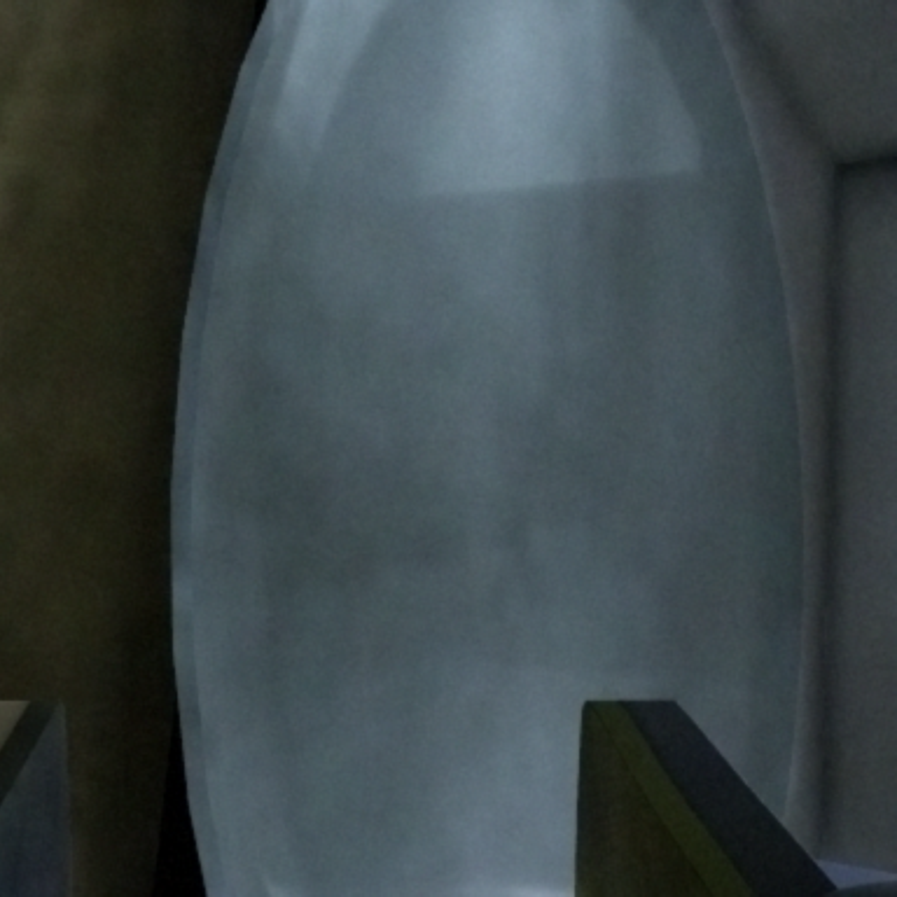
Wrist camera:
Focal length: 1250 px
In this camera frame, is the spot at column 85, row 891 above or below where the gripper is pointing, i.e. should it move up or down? Down.
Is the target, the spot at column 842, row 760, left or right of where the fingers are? Right.
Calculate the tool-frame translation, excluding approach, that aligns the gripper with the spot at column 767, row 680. Right: 112 millimetres; down: 47 millimetres.
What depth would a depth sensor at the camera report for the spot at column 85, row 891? Approximately 190 millimetres.
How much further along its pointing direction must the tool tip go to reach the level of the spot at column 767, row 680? Approximately 193 millimetres.
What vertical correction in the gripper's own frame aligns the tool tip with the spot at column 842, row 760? Down: 88 millimetres.
